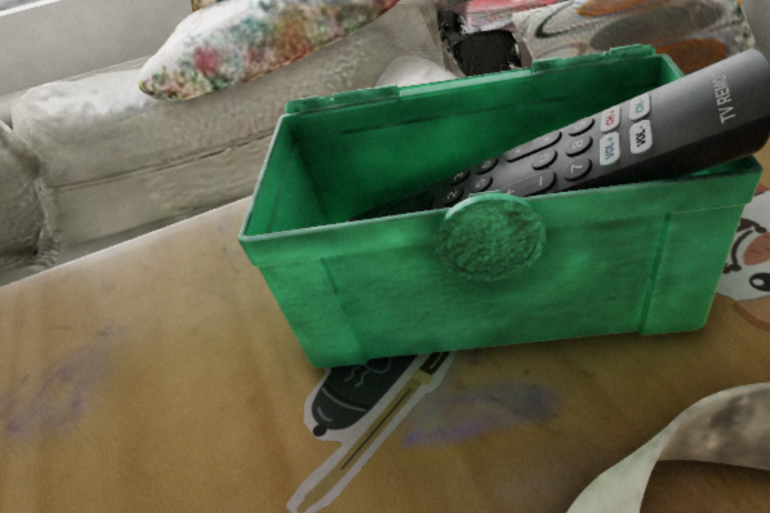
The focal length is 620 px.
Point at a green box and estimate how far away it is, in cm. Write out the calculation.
Pixel: (446, 275)
Opposite edges: (240, 230), (760, 177)
Span in the image = sqrt((760 - 240)^2 + (230 - 177)^2) = 523 px
True span: about 14.1 cm
Distance from the camera = focal length * true span / span in the image = 620 * 14.1 / 523 = 16.7 cm
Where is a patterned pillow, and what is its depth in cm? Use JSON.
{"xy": [285, 34], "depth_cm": 137.0}
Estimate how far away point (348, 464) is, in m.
0.18
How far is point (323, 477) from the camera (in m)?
0.18
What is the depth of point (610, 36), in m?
1.27
